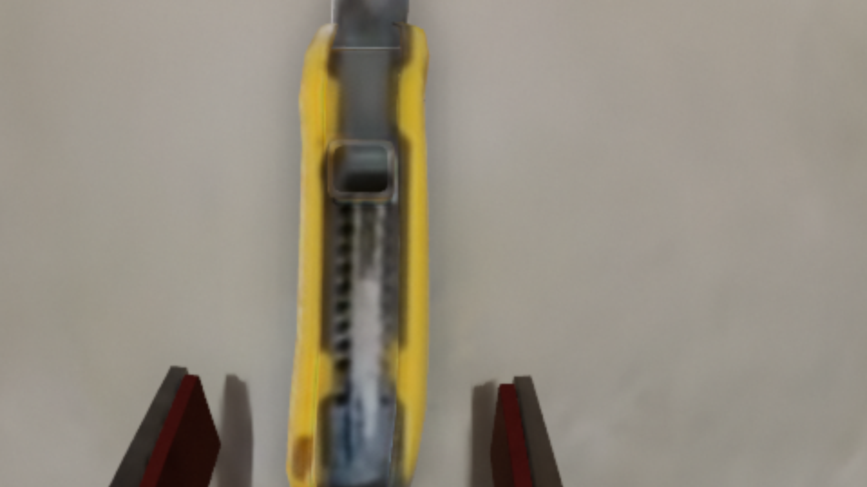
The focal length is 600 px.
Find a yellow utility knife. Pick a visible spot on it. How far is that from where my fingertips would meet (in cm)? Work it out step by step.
Where the fingertips would meet: at (348, 420), depth ≈ 11.6 cm
Yellow utility knife: at (344, 314), depth ≈ 14.9 cm
Ahead = object depth − fingertip depth = 14.9 − 11.6 = 3.3 cm
Right of the fingertips ≈ -0.4 cm
Down from the fingertips ≈ -1.4 cm
Distance = √(ahead² + right² + down²) = √(3.3² + (-0.4)² + (-1.4)²) = 3.6 cm
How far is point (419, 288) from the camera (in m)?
0.146
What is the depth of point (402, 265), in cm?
14.5
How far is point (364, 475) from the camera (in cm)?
14.3
